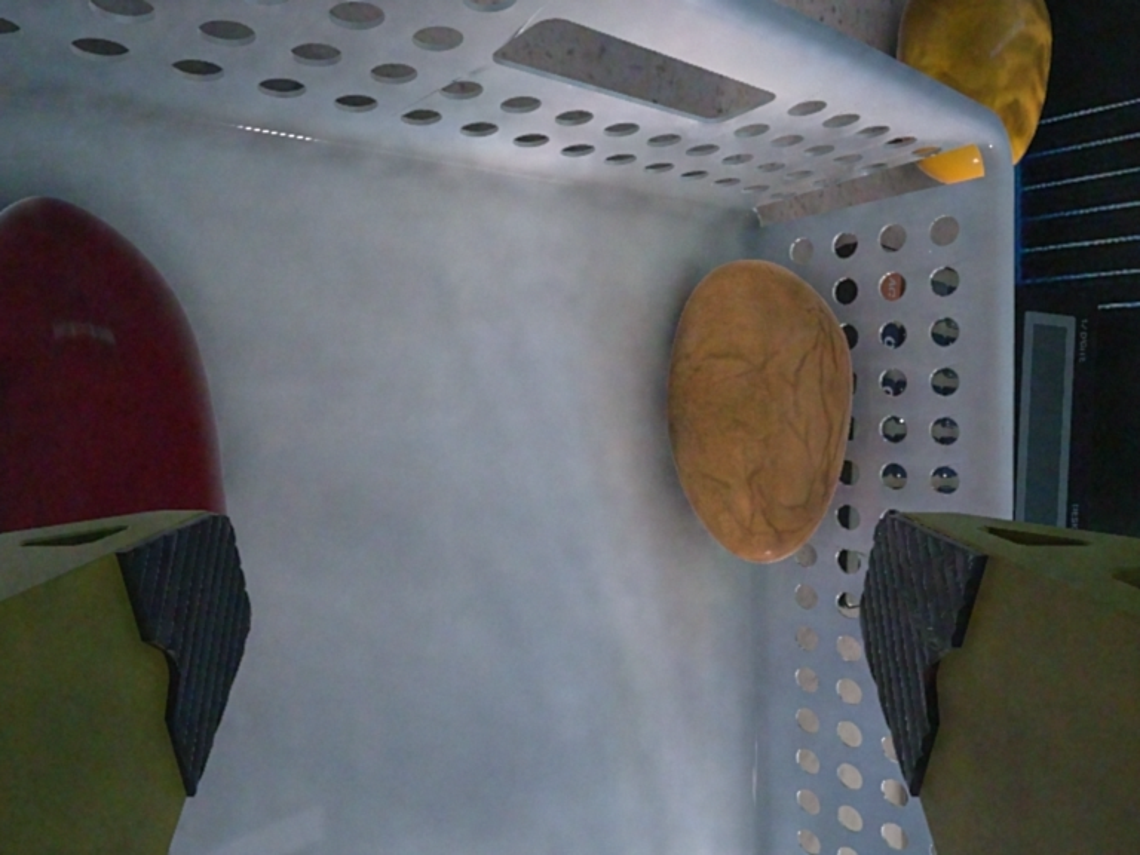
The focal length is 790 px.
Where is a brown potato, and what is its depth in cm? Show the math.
Location: (732, 394)
Edges: (759, 260), (759, 562)
Apparent span = 562 - 260 = 302 px
Actual span ~ 8.9 cm
Depth = focal length * actual span / apparent span = 790 * 8.9 / 302 = 23.3 cm
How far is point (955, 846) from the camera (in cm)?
6.1
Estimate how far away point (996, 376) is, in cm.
22.3
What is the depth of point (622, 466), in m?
0.24
